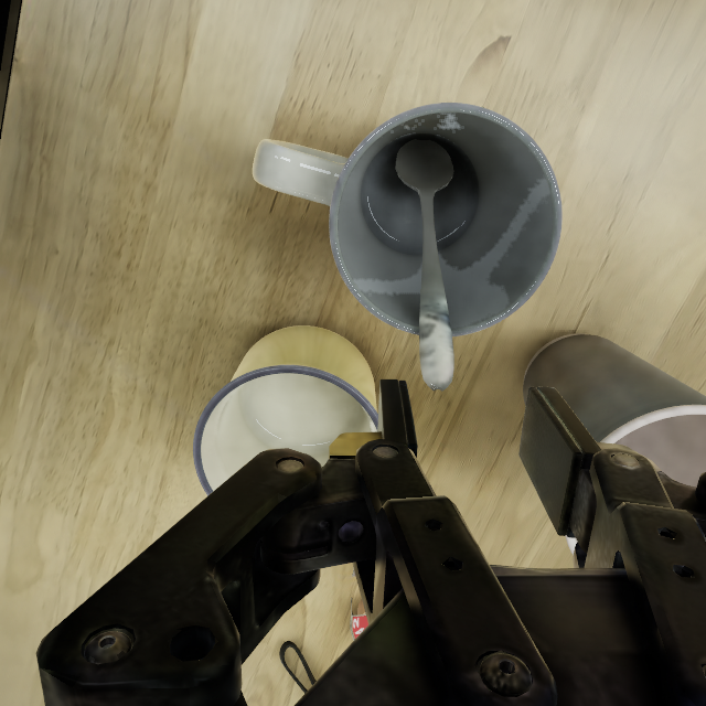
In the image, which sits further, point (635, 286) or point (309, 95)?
point (635, 286)

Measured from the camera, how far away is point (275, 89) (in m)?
0.33

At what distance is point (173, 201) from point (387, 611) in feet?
1.01

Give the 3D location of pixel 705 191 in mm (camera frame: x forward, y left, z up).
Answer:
(344, -194, 89)

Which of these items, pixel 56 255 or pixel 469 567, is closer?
pixel 469 567

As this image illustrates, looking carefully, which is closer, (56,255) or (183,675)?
(183,675)

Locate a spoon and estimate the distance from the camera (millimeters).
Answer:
[429,158], 318 millimeters

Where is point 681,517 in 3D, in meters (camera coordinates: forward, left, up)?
(0.098, -0.052, -0.026)

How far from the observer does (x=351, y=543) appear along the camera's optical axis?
0.398 ft

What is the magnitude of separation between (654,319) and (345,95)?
0.22 m

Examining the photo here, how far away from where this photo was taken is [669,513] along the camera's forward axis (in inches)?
3.91

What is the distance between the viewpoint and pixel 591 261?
0.36 meters

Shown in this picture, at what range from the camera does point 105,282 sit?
14.42 inches

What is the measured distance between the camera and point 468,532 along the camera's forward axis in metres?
0.09

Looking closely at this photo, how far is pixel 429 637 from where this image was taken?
76 millimetres

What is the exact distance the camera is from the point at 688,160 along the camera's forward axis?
338 millimetres

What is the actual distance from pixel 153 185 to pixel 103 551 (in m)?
0.25

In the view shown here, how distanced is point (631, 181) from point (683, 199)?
0.03 metres
